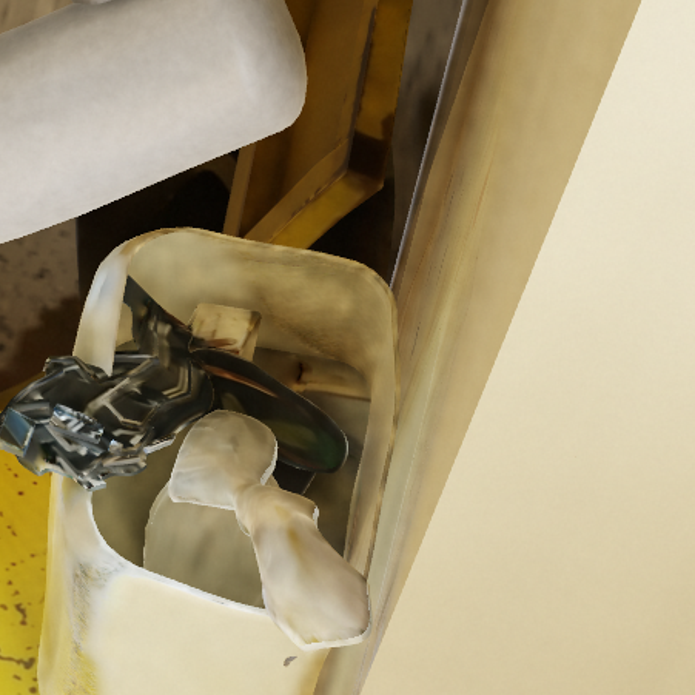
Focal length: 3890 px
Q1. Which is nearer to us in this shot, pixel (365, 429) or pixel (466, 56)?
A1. pixel (365, 429)

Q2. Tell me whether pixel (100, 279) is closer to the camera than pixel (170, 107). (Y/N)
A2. N

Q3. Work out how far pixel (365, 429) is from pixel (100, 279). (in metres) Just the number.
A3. 0.19

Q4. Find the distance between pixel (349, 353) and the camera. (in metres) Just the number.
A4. 2.09

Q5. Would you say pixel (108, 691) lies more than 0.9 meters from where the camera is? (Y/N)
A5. Y

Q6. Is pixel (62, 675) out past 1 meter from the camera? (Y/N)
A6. Y

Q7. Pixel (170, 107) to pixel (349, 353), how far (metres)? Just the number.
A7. 0.44

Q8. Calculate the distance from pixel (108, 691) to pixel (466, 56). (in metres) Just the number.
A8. 0.83

